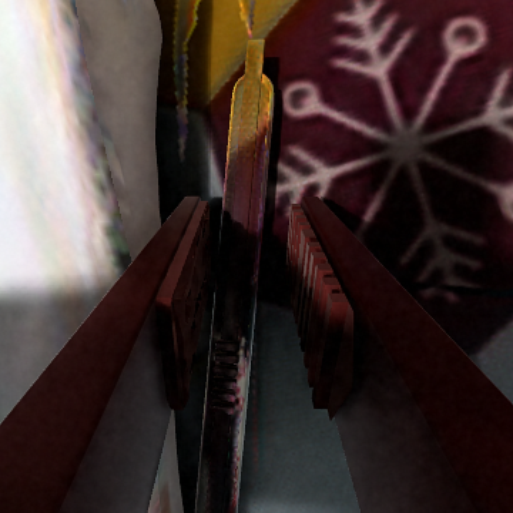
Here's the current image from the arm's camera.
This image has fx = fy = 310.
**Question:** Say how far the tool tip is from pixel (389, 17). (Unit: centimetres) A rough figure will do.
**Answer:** 7 centimetres

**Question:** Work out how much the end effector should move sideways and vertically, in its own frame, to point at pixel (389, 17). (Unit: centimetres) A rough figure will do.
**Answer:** right: 4 centimetres, up: 5 centimetres

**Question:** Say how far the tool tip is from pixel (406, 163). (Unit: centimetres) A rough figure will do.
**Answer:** 5 centimetres

